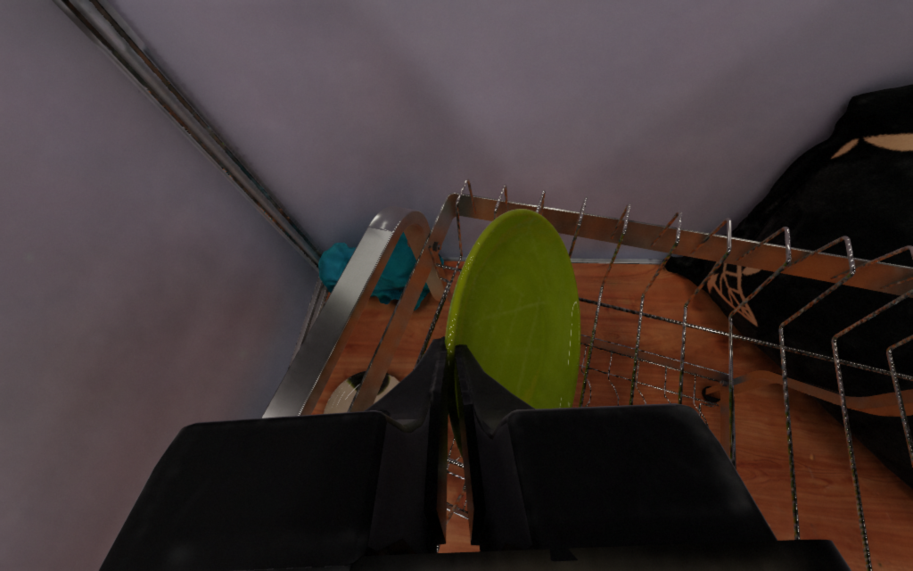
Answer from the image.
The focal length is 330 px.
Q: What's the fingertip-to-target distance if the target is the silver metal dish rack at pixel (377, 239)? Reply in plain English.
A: The fingertips are 9.6 centimetres from the silver metal dish rack.
